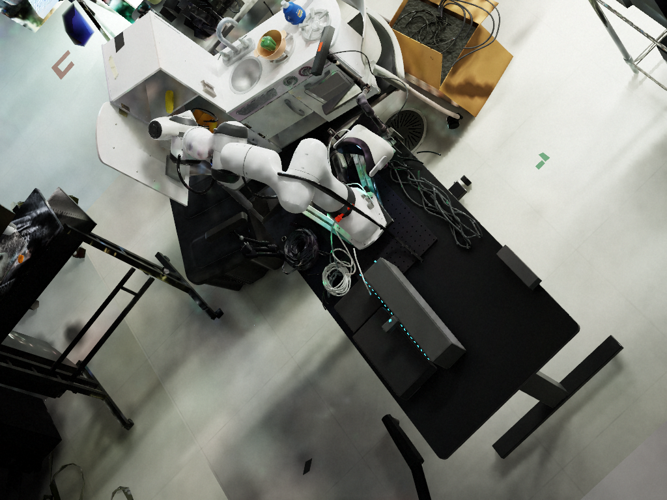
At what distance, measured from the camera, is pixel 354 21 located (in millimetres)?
4477

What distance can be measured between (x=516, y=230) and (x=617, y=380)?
76.3cm

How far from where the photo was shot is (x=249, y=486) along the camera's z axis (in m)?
4.506

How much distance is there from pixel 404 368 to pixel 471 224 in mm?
537

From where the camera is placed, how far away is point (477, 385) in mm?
3274

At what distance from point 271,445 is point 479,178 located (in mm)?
1465

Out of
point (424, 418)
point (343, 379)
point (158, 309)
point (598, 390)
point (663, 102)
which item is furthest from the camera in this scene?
point (158, 309)

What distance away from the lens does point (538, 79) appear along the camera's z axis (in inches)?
174.27

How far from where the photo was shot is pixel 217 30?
4032mm

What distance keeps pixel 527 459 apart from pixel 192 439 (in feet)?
5.358

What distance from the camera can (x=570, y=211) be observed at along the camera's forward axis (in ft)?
13.565

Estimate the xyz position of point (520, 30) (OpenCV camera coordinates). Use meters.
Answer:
(0.821, -0.967, 4.563)

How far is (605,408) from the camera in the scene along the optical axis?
12.435 feet

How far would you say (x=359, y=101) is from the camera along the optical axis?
358.8 centimetres

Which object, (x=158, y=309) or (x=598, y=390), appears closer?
(x=598, y=390)

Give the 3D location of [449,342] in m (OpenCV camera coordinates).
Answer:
(0.362, 0.288, 3.245)
